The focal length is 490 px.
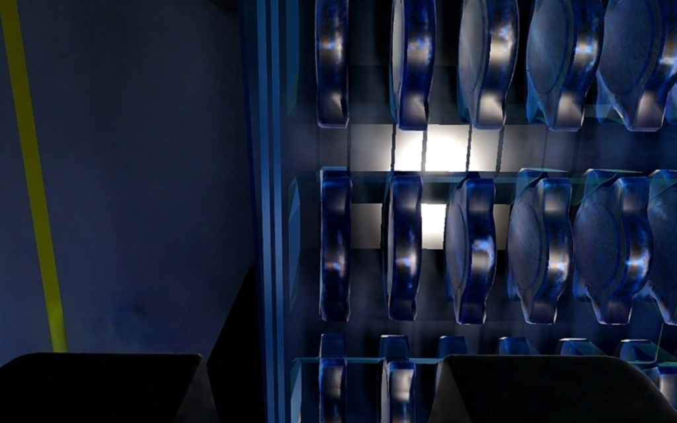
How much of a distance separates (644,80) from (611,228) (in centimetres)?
4.1

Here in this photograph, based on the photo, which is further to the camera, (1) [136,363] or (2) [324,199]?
(2) [324,199]

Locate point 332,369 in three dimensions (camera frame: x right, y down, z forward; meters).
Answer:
(-0.002, 0.049, 0.152)

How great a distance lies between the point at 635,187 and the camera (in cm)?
13.5

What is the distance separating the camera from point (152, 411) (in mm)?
42

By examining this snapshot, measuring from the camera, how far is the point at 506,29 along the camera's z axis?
0.120 meters

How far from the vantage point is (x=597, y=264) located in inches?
5.86

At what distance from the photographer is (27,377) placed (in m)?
0.045

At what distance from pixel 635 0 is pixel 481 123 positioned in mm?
51

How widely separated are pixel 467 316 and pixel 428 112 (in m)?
0.061

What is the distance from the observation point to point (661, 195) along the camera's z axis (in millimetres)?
151

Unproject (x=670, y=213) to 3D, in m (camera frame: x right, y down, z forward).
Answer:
(0.099, 0.000, 0.146)

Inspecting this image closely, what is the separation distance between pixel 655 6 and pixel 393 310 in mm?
104

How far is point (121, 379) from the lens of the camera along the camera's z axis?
0.045 metres

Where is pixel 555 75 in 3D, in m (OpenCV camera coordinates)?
(0.057, -0.036, 0.130)

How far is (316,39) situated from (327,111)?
1.8 cm

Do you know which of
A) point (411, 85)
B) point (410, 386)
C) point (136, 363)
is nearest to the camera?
point (136, 363)

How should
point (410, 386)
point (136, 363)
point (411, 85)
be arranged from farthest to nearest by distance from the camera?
point (410, 386) > point (411, 85) > point (136, 363)

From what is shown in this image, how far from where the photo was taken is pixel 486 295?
14.2 centimetres

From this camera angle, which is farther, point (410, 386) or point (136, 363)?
point (410, 386)

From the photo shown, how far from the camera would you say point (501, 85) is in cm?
12.7

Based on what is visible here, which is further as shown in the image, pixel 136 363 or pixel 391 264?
pixel 391 264

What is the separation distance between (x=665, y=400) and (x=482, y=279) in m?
0.093
